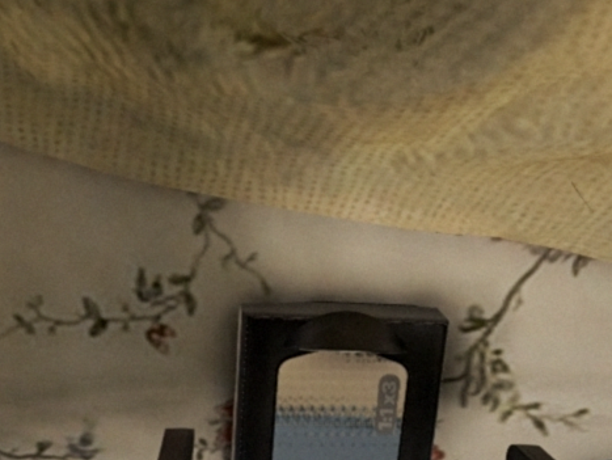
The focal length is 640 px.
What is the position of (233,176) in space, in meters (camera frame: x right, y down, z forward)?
(-0.020, -0.014, 0.174)

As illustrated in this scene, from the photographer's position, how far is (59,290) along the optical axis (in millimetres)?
175

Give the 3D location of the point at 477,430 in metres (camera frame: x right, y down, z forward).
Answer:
(0.053, 0.064, 0.205)

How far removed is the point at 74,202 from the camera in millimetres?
172

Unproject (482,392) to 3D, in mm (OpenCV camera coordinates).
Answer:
(53, 50, 199)

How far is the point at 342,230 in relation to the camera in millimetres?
184

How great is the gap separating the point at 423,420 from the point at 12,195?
13.3 centimetres

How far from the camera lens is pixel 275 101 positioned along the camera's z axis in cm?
14.3

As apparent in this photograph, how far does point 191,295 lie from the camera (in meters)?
0.18

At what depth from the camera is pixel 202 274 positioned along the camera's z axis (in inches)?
7.19

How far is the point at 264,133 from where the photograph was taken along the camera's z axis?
16.4 centimetres

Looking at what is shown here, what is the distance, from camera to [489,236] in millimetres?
189

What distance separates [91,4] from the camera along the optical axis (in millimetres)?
135
